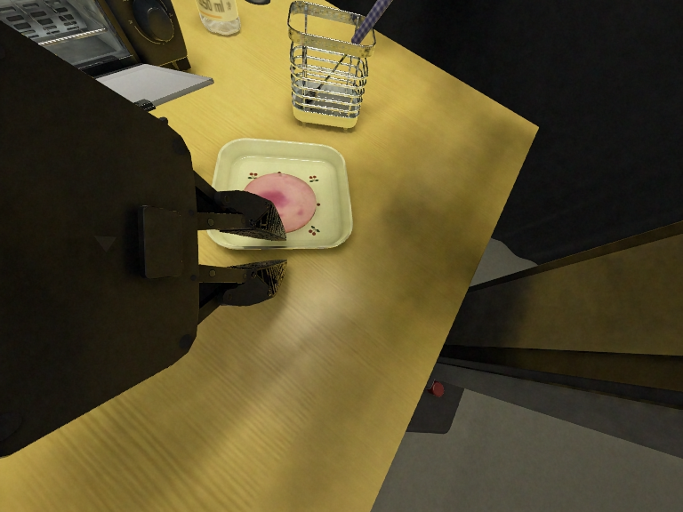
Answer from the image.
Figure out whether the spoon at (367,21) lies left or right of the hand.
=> Right.
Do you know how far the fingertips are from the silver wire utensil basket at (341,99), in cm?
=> About 28.9 cm.
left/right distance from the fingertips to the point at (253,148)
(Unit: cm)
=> 6.2 cm to the left.
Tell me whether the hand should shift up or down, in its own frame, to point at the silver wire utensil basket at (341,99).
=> Up.
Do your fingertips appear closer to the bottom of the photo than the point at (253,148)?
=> Yes.
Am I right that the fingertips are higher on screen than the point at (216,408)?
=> Yes.
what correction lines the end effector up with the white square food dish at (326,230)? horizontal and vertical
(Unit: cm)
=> 3.6 cm to the right; 2.4 cm up.
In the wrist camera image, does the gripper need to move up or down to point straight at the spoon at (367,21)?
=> Up.
